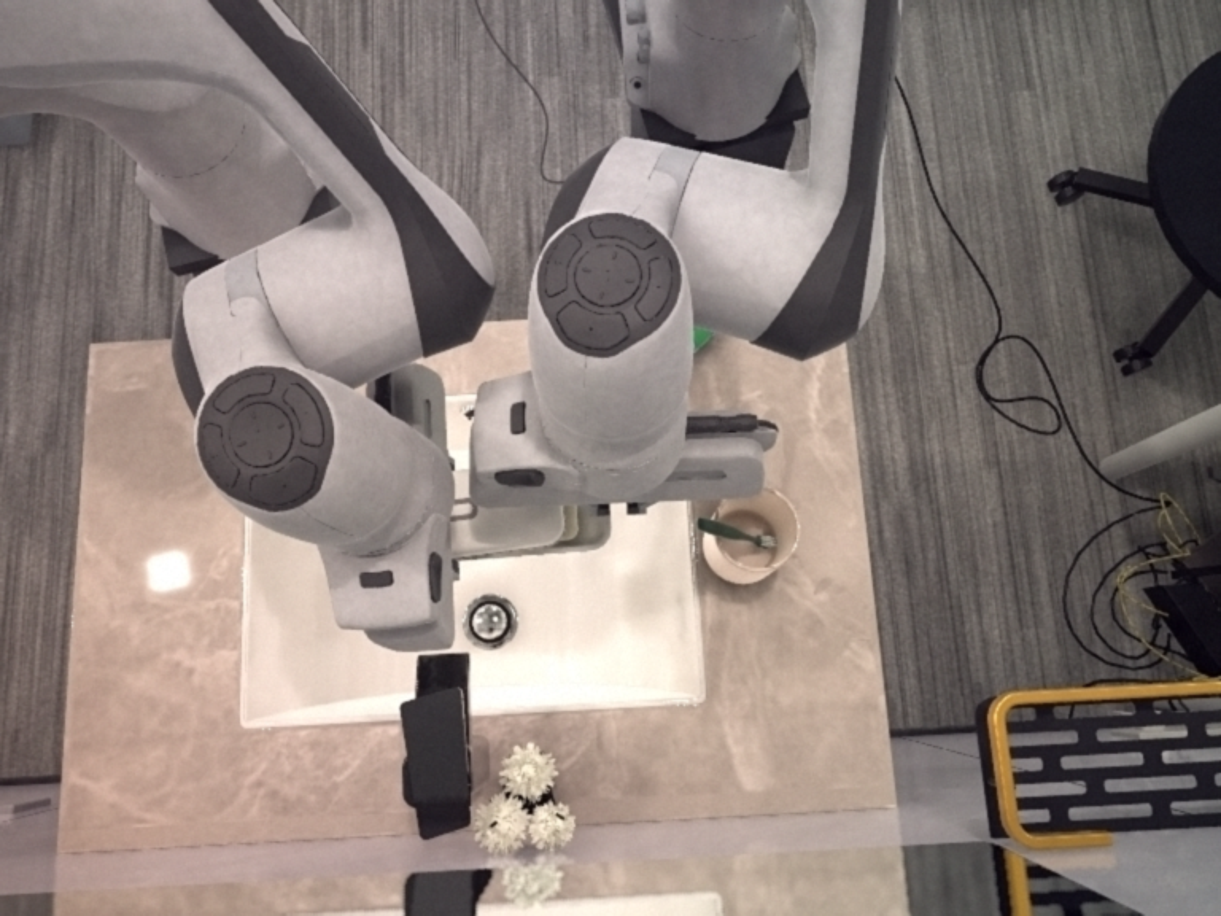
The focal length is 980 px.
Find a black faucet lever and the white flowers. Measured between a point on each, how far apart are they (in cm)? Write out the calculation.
Black faucet lever: at (445, 772), depth ≈ 75.7 cm
White flowers: at (544, 827), depth ≈ 77.7 cm
Offset across the image ≈ 9.0 cm
Depth offset = 77.7 − 75.7 = 2.0 cm
Total distance = √(offset across the image² + depth offset²) = √(9.0² + 2.0²) = 9.2 cm
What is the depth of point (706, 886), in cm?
54.7
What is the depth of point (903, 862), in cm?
58.0
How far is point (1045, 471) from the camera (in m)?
1.78
